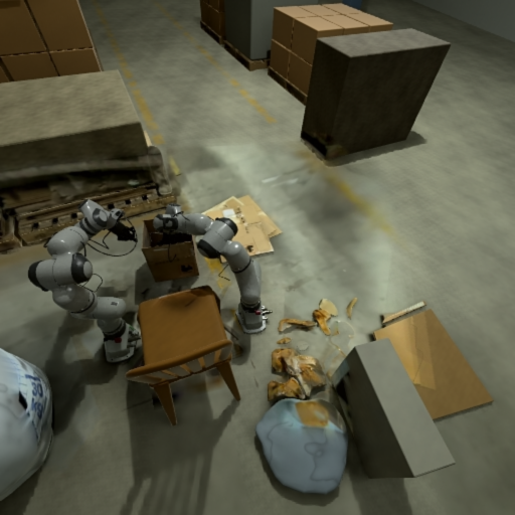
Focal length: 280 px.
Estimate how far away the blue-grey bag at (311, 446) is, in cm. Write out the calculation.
Real size: about 39.1 cm
Edge pixels: (261, 446), (347, 446)
Size in pixels = 347 - 261 = 86 px
Distance = focal length * real size / size in pixels = 280 * 39.1 / 86 = 127.3 cm
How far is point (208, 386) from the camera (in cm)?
151.5
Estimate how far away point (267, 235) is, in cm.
218.3
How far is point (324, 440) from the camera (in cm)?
129.3
